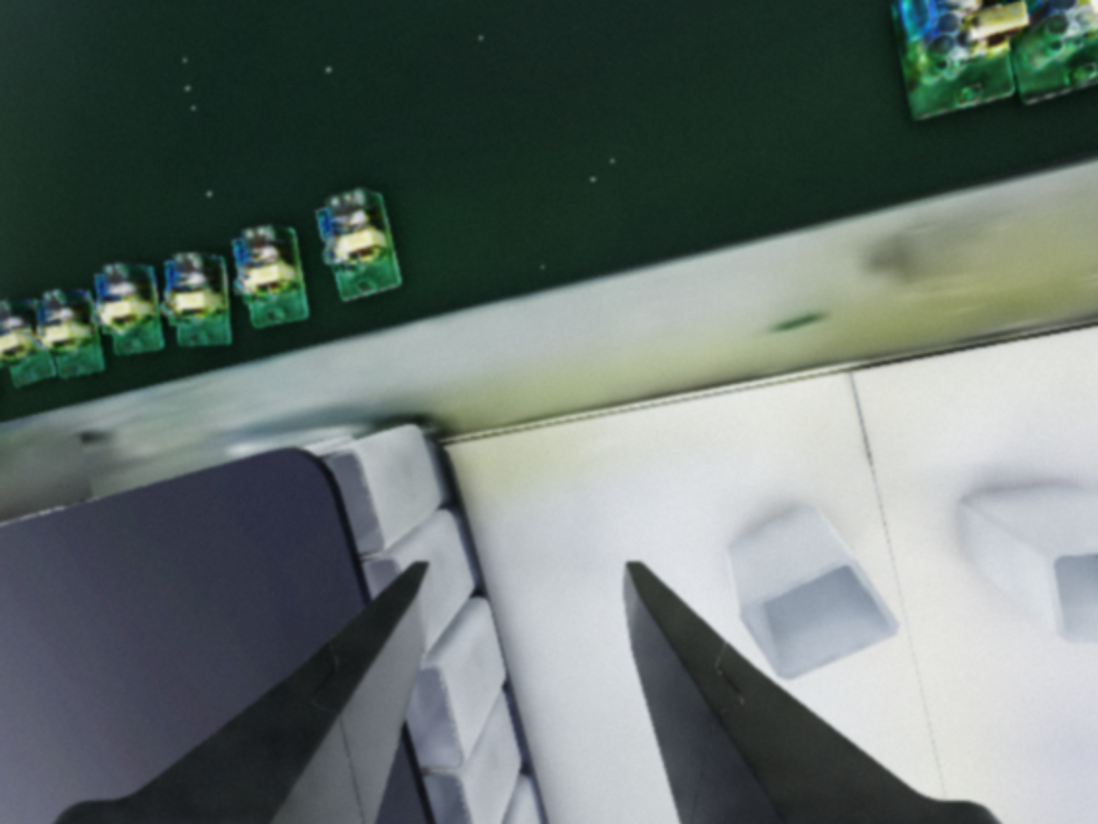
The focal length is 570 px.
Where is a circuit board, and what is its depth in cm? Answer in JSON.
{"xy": [182, 305], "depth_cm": 26.7}
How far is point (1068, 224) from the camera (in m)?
0.18
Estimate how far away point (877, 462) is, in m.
0.20
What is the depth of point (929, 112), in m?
0.20
